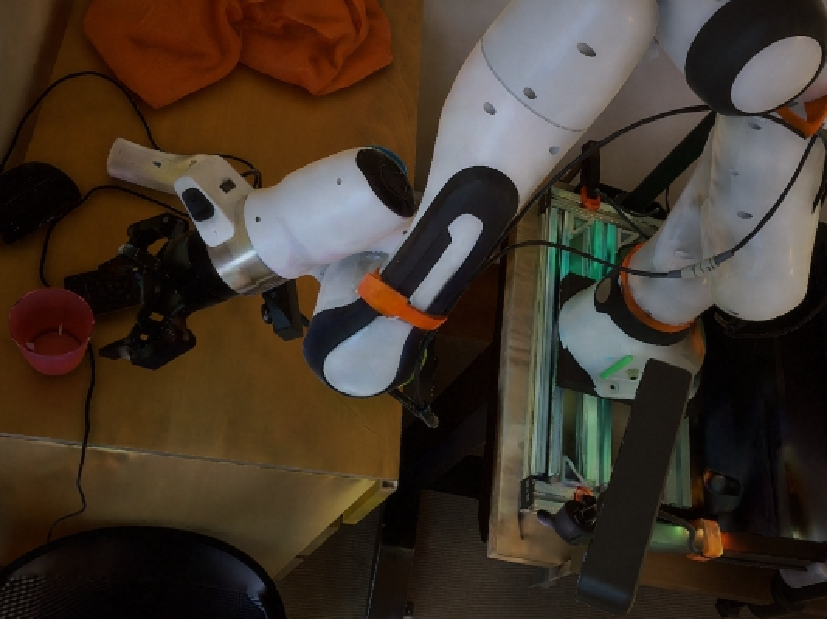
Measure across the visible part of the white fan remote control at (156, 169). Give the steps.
Real span ≈ 4.8 cm
Endpoints: (153, 189), (160, 152)
Apparent span = √((160 − 153)² + (189 − 152)²) = 38 px
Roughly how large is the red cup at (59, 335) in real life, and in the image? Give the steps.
Real span ≈ 8.4 cm
Endpoints: (21, 297), (82, 357)
Apparent span = √((82 − 21)² + (357 − 297)²) = 86 px
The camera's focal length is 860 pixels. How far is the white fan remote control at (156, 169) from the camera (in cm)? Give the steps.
Depth = focal length × real span / apparent span = 860 × 4.8 / 38 = 108.6 cm
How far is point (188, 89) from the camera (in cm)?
113.4
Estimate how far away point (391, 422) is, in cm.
105.7
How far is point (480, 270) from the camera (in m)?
0.731
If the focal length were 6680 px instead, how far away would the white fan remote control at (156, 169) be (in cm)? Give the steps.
Depth = focal length × real span / apparent span = 6680 × 4.8 / 38 = 843.8 cm
